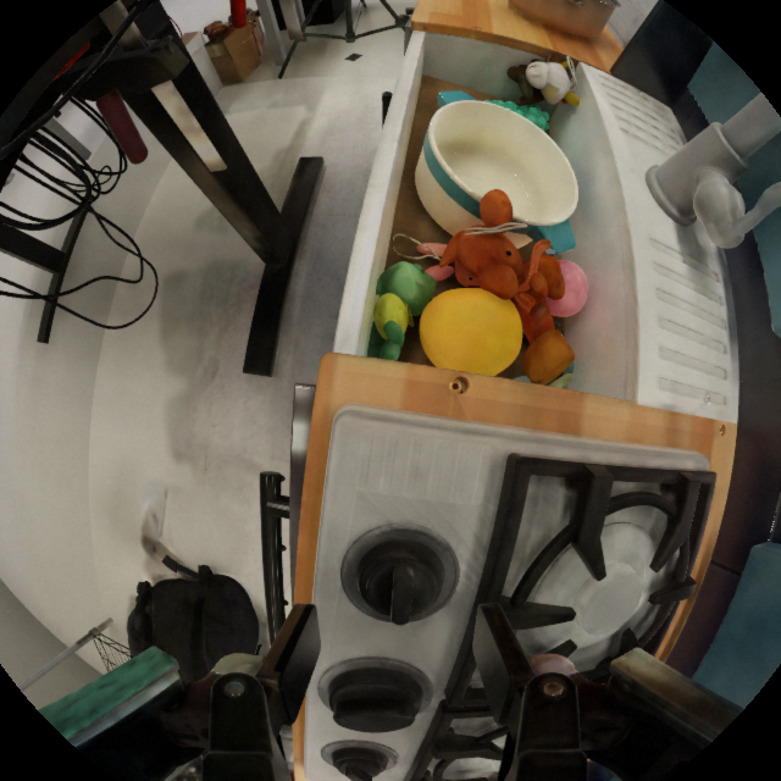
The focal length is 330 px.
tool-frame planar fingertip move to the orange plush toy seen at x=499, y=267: right: 5.9 centimeters, up: 14.9 centimeters
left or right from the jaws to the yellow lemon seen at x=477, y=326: right
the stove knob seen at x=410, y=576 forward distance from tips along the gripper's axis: 1.1 centimeters
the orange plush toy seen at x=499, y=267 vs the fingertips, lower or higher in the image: higher
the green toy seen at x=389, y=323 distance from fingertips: 14.6 centimeters
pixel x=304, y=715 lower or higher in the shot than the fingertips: lower
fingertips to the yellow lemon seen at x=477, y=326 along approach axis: 7.3 centimeters
